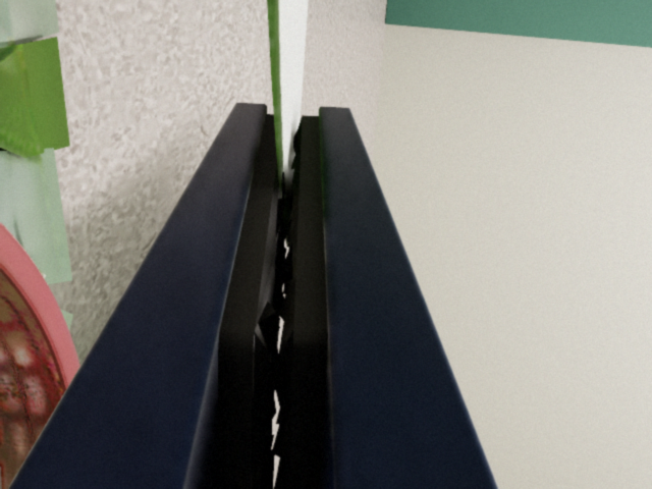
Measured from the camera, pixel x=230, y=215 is 5.5 cm away.
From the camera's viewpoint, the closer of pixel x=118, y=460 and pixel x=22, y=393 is pixel x=118, y=460.
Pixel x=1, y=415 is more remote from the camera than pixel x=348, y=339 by 35.9 cm.
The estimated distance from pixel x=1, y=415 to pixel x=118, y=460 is 41.2 cm.
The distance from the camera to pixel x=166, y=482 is 3.0 cm.
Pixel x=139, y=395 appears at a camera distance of 3.5 cm.
